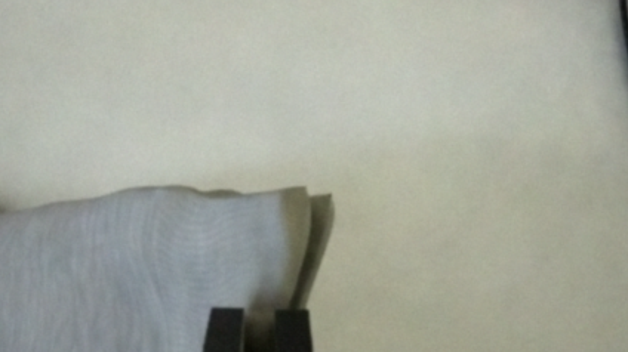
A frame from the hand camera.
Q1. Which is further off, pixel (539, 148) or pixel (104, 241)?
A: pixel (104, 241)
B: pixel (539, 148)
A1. B

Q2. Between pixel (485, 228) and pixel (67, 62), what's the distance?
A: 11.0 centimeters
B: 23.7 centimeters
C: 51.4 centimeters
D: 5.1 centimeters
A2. B

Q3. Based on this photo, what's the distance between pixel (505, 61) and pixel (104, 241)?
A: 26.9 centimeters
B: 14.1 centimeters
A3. A

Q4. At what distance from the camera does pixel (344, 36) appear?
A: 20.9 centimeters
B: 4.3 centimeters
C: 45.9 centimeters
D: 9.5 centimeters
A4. C

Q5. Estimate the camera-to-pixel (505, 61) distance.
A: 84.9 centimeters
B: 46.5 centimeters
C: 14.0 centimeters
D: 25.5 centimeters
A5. B

